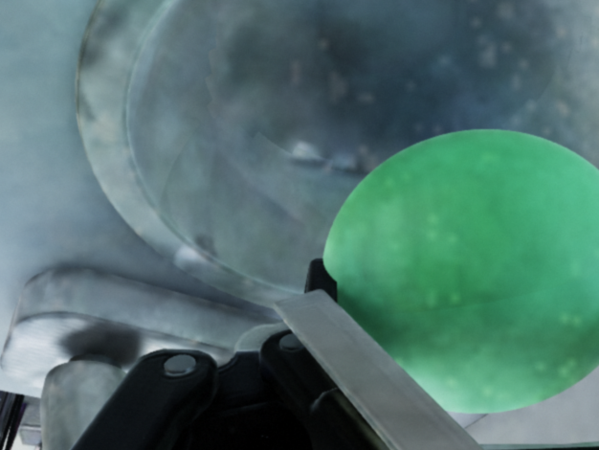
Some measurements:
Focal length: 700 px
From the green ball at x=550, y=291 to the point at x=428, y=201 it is 28 mm.
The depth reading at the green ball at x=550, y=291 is 127 mm.
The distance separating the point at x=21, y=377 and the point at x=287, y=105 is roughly 132 mm.
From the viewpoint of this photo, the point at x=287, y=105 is 244 mm away.
